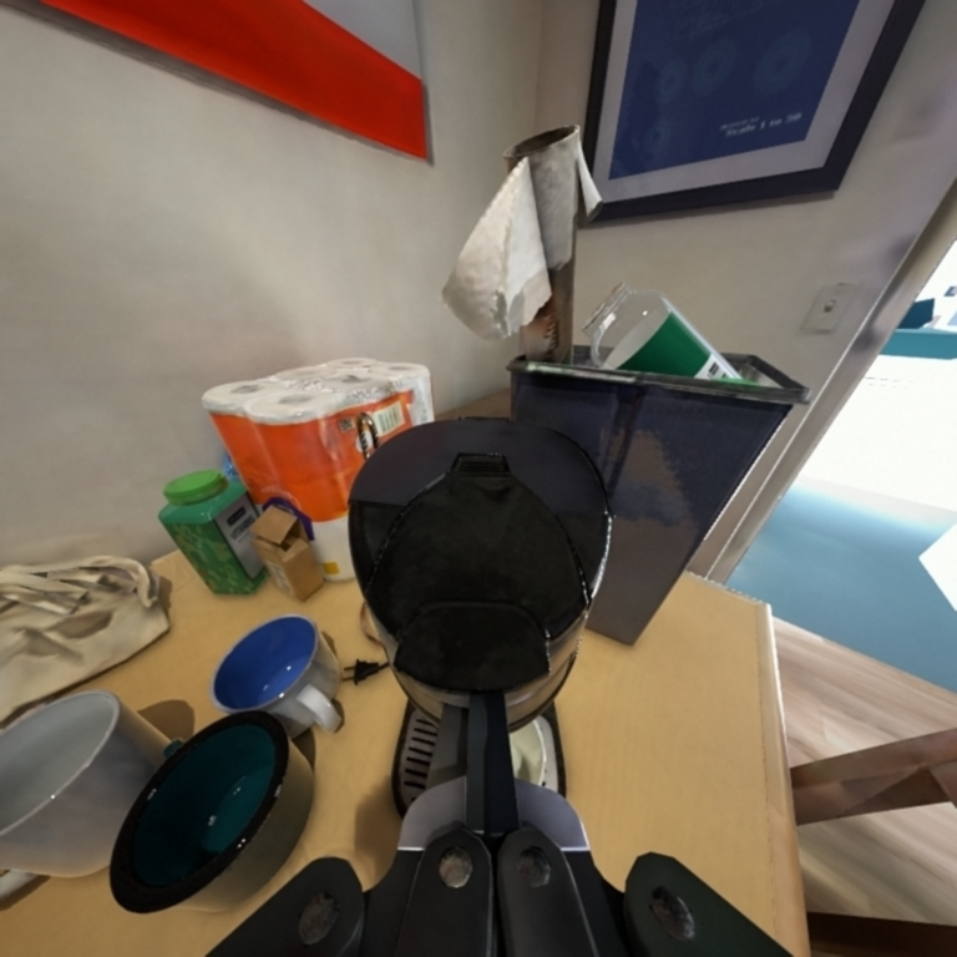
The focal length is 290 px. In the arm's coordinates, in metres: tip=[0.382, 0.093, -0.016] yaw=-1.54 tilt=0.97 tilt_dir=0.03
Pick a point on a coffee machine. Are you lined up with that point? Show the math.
Coffee machine: pixel (480, 565)
Spot straight below the gripper: (485, 753)
Error right in the image ≈ -0.001 m
Error up in the image ≈ 0.050 m
Image right, in the arm's axes = (cos(yaw), sin(yaw)) = (cos(-1.54), sin(-1.54)) = (0.031, -1.000)
Image up, in the arm's axes = (-sin(yaw), cos(yaw)) = (1.000, 0.031)
Move = error right × image right + error up × image up = -0.001 × (0.031, -1.000) + 0.050 × (1.000, 0.031) = (0.050, 0.003) m
Goal = tip + move = (0.382, 0.093) + (0.050, 0.003) = (0.432, 0.096) m
Length of the move = √(0.050² + 0.003²) = 0.050 m
Lined up (within 0.02 m)? 0.050 ≥ 0.02, so no
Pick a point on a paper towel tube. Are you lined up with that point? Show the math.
Paper towel tube: pixel (517, 247)
Spot straight below the gripper: (485, 753)
Error right in the image ≈ 0.022 m
Error up in the image ≈ 0.188 m
Image right, in the arm's axes = (cos(yaw), sin(yaw)) = (cos(-1.54), sin(-1.54)) = (0.031, -1.000)
Image up, in the arm's axes = (-sin(yaw), cos(yaw)) = (1.000, 0.031)
Move = error right × image right + error up × image up = 0.022 × (0.031, -1.000) + 0.188 × (1.000, 0.031) = (0.189, -0.016) m
Goal = tip + move = (0.382, 0.093) + (0.189, -0.016) = (0.571, 0.077) m
Length of the move = √(0.189² + (-0.016)²) = 0.190 m
Lined up (within 0.02 m)? 0.190 ≥ 0.02, so no
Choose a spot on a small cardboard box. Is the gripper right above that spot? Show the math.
Small cardboard box: pixel (273, 538)
Spot straight below the gripper: (485, 753)
Error right in the image ≈ -0.289 m
Error up in the image ≈ 0.269 m
Image right, in the arm's axes = (cos(yaw), sin(yaw)) = (cos(-1.54), sin(-1.54)) = (0.031, -1.000)
Image up, in the arm's axes = (-sin(yaw), cos(yaw)) = (1.000, 0.031)
Move = error right × image right + error up × image up = -0.289 × (0.031, -1.000) + 0.269 × (1.000, 0.031) = (0.260, 0.297) m
Goal = tip + move = (0.382, 0.093) + (0.260, 0.297) = (0.642, 0.390) m
Length of the move = √(0.260² + 0.297²) = 0.395 m
Lined up (within 0.02 m)? 0.395 ≥ 0.02, so no
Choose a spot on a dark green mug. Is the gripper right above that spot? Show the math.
Dark green mug: pixel (221, 831)
Spot straight below the gripper: (485, 753)
Error right in the image ≈ -0.233 m
Error up in the image ≈ 0.020 m, after correcting for the viewing angle (in raw pixels, the point is below the landing spot)
Image right, in the arm's axes = (cos(yaw), sin(yaw)) = (cos(-1.54), sin(-1.54)) = (0.031, -1.000)
Image up, in the arm's axes = (-sin(yaw), cos(yaw)) = (1.000, 0.031)
Move = error right × image right + error up × image up = -0.233 × (0.031, -1.000) + 0.020 × (1.000, 0.031) = (0.013, 0.234) m
Goal = tip + move = (0.382, 0.093) + (0.013, 0.234) = (0.395, 0.327) m
Length of the move = √(0.013² + 0.234²) = 0.234 m
Lined up (within 0.02 m)? 0.234 ≥ 0.02, so no
